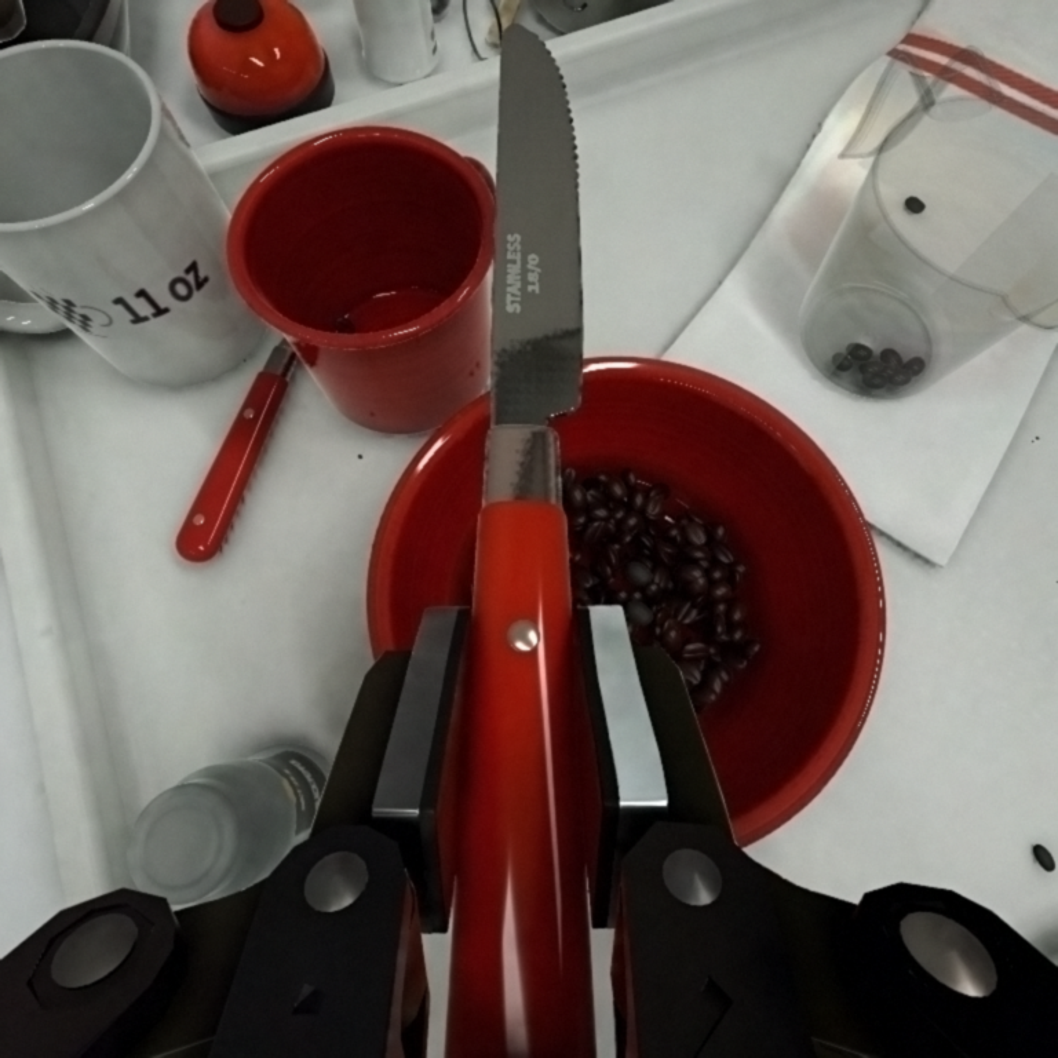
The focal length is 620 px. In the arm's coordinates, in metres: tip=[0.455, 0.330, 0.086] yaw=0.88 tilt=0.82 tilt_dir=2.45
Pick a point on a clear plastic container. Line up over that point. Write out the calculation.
Clear plastic container: at (959, 251)
Going straight down, the gripper lands at: (526, 691)
Gap right in the image ≈ 0.181 m
Gap up in the image ≈ 0.176 m
Image right, in the arm's axes = (cos(yaw), sin(yaw)) = (cos(0.88), sin(0.88)) = (0.637, 0.771)
Image up, in the arm's axes = (-sin(yaw), cos(yaw)) = (-0.771, 0.637)
Move = gap right × image right + gap up × image up = 0.181 × (0.637, 0.771) + 0.176 × (-0.771, 0.637) = (-0.020, 0.252) m
Goal = tip + move = (0.455, 0.330) + (-0.020, 0.252) = (0.435, 0.582) m
Distance to move = √((-0.020)² + 0.252²) = 0.253 m
Lined up before the move (within 0.02 m)? 0.253 ≥ 0.02, so no
